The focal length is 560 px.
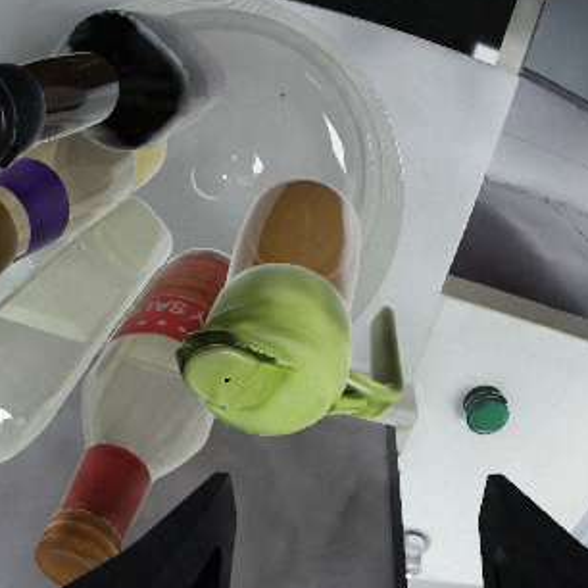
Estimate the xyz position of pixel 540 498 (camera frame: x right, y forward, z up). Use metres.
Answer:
(0.235, 0.477, -0.195)

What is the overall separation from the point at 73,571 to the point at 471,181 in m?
0.322

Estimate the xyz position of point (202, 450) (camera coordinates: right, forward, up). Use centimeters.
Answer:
(-5.6, 33.0, -9.5)

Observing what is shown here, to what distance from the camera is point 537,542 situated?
0.234ft

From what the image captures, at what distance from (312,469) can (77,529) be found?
189 mm

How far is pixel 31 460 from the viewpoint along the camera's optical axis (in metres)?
0.284

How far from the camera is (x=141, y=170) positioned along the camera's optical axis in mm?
297

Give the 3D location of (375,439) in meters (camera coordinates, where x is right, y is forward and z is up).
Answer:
(0.057, 0.382, -0.102)

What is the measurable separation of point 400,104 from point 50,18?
246 mm

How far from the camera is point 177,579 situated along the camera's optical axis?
0.240 ft

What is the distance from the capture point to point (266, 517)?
0.296 m

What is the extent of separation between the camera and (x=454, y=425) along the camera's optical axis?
0.445 m

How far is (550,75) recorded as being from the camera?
2.589ft

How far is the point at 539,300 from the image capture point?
1.609 ft

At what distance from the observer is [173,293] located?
0.989ft

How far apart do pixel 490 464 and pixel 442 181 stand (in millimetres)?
259
